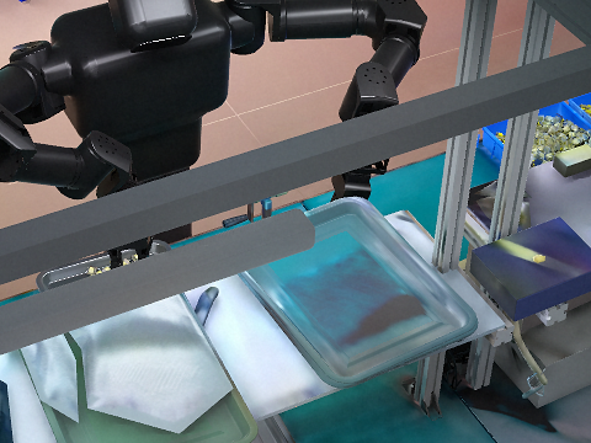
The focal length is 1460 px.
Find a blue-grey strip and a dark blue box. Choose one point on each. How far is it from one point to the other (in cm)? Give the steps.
Blue-grey strip: at (208, 297), depth ≈ 244.4 cm
Dark blue box: at (547, 281), depth ≈ 242.3 cm
Gap in the image plane ≈ 56.4 cm
Depth gap = 244.4 − 242.3 = 2.1 cm
Total distance = √(gap in the image plane² + depth gap²) = √(56.4² + 2.1²) = 56.4 cm
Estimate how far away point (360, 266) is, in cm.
250.2
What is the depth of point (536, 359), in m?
2.684
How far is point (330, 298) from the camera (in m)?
2.444
